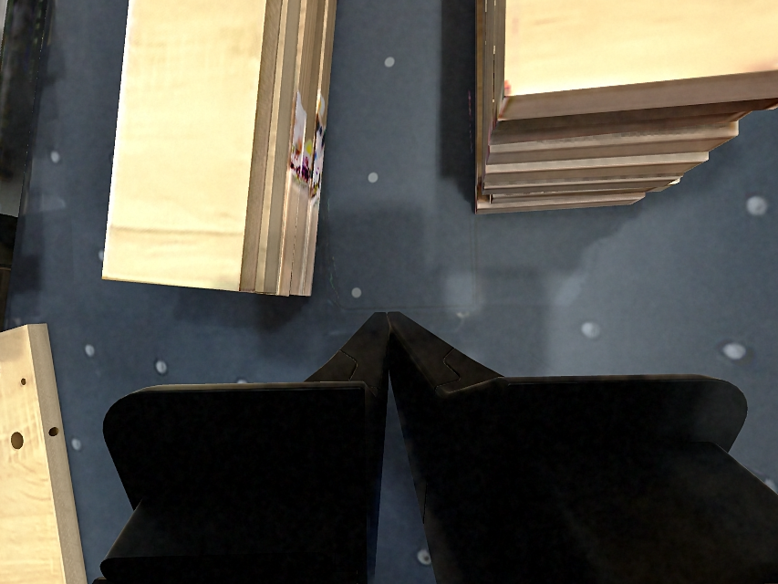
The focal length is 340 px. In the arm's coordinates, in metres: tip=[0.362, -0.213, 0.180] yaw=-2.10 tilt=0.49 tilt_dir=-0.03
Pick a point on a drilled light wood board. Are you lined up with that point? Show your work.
Drilled light wood board: pixel (36, 516)
Where the gripper would land: (418, 314)
Error right in the image ≈ -0.318 m
Error up in the image ≈ -0.166 m
Image right, in the arm's axes = (cos(yaw), sin(yaw)) = (cos(-2.10), sin(-2.10)) = (-0.505, -0.863)
Image up, in the arm's axes = (-sin(yaw), cos(yaw)) = (0.863, -0.505)
Move = error right × image right + error up × image up = -0.318 × (-0.505, -0.863) + (-0.166) × (0.863, -0.505) = (0.017, 0.358) m
Target = tip + move = (0.362, -0.213) + (0.017, 0.358) = (0.379, 0.145) m
Length of the move = √(0.017² + 0.358²) = 0.358 m
Lined up (within 0.02 m)? 0.358 ≥ 0.02, so no
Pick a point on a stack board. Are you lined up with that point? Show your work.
Stack board: pixel (567, 193)
Where the gripper would land: (418, 314)
Error right in the image ≈ 0.086 m
Error up in the image ≈ 0.067 m
Image right, in the arm's axes = (cos(yaw), sin(yaw)) = (cos(-2.10), sin(-2.10)) = (-0.505, -0.863)
Image up, in the arm's axes = (-sin(yaw), cos(yaw)) = (0.863, -0.505)
Move = error right × image right + error up × image up = 0.086 × (-0.505, -0.863) + 0.067 × (0.863, -0.505) = (0.014, -0.108) m
Target = tip + move = (0.362, -0.213) + (0.014, -0.108) = (0.376, -0.321) m
Length of the move = √(0.014² + (-0.108)²) = 0.109 m
Lined up (within 0.02 m)? 0.109 ≥ 0.02, so no
